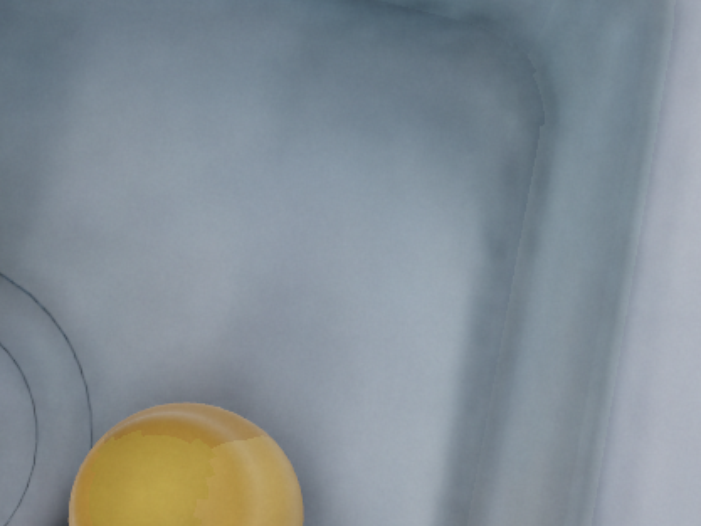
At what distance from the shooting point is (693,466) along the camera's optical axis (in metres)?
0.167

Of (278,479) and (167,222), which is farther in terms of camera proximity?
(167,222)

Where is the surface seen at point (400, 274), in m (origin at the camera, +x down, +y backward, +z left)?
(0.002, -0.230, -0.008)

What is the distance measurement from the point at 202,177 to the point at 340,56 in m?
0.031

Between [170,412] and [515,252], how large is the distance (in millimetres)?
65

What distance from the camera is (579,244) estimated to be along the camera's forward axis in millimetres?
198

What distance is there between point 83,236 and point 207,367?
0.030 m

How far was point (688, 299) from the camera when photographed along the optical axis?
6.79 inches

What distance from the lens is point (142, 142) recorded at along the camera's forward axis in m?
0.236

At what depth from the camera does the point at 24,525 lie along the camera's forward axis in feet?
0.722

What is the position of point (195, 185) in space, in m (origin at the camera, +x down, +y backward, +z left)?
(-0.013, -0.234, 0.025)

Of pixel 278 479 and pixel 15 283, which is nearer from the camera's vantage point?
pixel 278 479

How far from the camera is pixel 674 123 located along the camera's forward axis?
0.180 meters

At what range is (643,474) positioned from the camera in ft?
0.547

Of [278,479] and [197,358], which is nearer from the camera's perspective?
[278,479]

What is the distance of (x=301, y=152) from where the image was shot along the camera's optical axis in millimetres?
236

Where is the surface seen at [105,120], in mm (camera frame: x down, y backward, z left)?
(-23, -237, 40)

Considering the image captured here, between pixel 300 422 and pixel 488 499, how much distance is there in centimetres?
3.2

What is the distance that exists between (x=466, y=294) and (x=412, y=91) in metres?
0.036

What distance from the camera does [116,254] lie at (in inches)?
9.09
